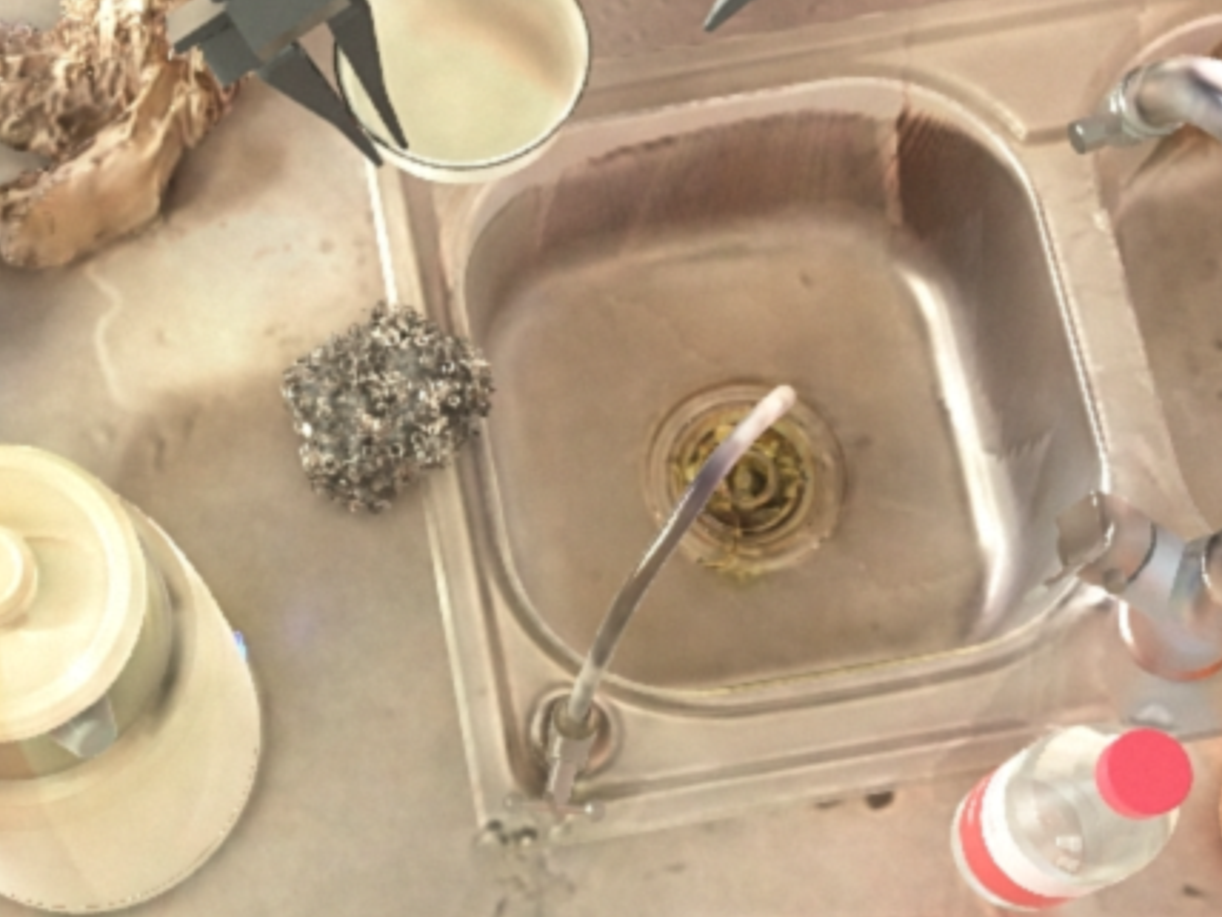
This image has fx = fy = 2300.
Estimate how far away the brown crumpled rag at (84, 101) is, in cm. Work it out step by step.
True size ≈ 11.9 cm
Opposite edges: (6, 23), (168, 185)
Apparent size = √((168 − 6)² + (185 − 23)²) = 229 px
Distance = focal length × true size / apparent size = 2300 × 11.9 / 229 = 119.5 cm
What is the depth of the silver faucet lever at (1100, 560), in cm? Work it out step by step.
True size ≈ 3.6 cm
Opposite edges: (1056, 541), (1131, 574)
Apparent size = √((1131 − 1056)² + (574 − 541)²) = 82 px
Distance = focal length × true size / apparent size = 2300 × 3.6 / 82 = 101.0 cm
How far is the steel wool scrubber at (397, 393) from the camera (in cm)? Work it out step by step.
True size ≈ 9.5 cm
Opposite edges: (303, 462), (468, 342)
Apparent size = √((468 − 303)² + (462 − 342)²) = 204 px
Distance = focal length × true size / apparent size = 2300 × 9.5 / 204 = 107.1 cm
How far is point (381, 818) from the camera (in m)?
1.048
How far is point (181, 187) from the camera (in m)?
1.146
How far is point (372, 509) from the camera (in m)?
1.092
